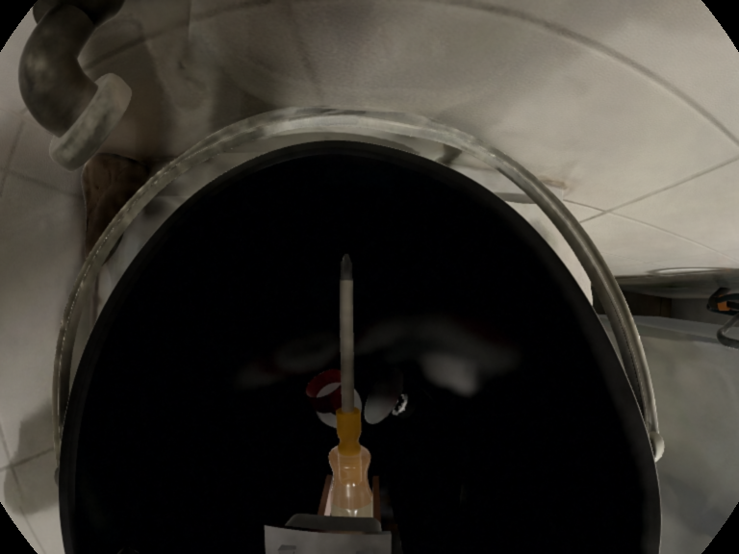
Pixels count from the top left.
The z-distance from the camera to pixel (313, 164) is eighteen centimetres.
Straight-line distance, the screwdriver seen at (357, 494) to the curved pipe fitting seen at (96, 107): seventeen centimetres.
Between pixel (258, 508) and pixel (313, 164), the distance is thirty-three centimetres.
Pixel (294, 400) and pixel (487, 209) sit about thirty-one centimetres from each other.
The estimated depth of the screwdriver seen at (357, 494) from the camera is twelve centimetres.
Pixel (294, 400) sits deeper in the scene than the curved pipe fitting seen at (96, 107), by thirty centimetres.
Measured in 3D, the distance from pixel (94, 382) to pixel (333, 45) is twenty-one centimetres.
